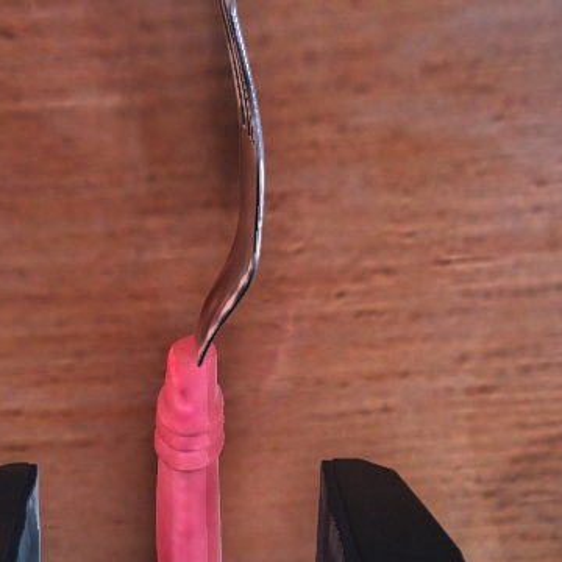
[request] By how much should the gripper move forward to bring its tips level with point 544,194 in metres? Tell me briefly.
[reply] Still 0.023 m.
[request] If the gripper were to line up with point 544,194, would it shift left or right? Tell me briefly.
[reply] Right, I think.
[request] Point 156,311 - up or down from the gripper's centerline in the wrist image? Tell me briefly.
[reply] Move the hand up.
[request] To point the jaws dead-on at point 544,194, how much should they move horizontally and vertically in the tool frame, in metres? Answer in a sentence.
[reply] It's 0.060 m right and 0.048 m up in the gripper's frame.
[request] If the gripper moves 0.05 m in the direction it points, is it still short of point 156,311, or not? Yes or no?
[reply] No.
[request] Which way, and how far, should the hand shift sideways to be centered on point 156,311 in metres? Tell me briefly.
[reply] Probably 0.004 m left.
